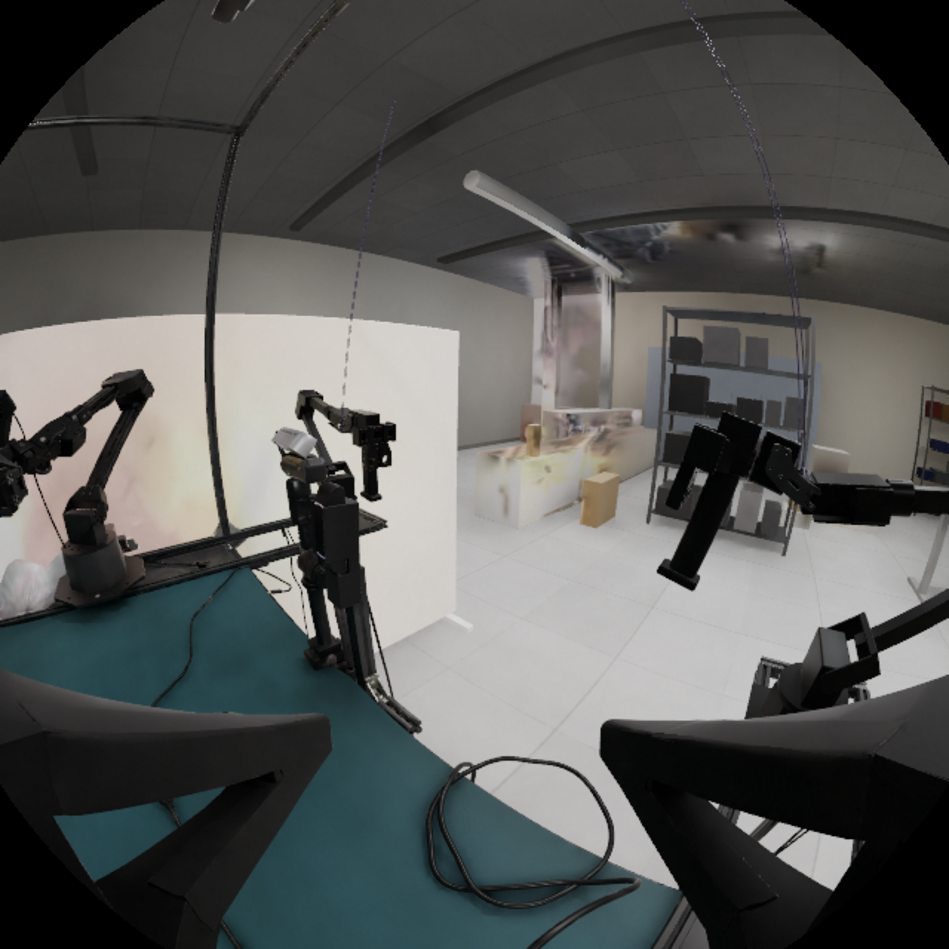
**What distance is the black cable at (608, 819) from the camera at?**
Approx. 242 millimetres

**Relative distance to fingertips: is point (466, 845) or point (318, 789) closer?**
Point (466, 845)

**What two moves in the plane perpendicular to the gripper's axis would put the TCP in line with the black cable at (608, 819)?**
Right: 125 millimetres, down: 228 millimetres

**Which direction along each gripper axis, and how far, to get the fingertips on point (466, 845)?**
Left: 4 millimetres, down: 226 millimetres, forward: 174 millimetres

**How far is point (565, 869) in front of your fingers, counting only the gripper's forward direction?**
Approx. 147 millimetres

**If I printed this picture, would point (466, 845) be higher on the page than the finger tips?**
No

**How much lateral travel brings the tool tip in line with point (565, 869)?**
Right: 76 millimetres

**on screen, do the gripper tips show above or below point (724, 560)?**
Below

